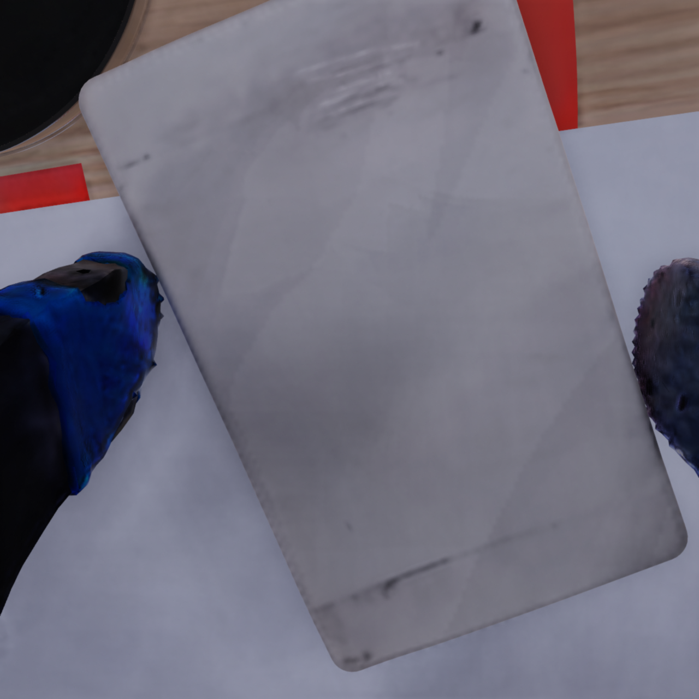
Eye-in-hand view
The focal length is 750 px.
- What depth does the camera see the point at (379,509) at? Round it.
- 12 cm
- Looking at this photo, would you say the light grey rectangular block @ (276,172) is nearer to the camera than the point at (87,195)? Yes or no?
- Yes
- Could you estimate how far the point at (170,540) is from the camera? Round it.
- 17 cm
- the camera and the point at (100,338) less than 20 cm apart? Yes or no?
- Yes
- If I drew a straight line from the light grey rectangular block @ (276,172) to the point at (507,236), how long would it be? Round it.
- 3 cm
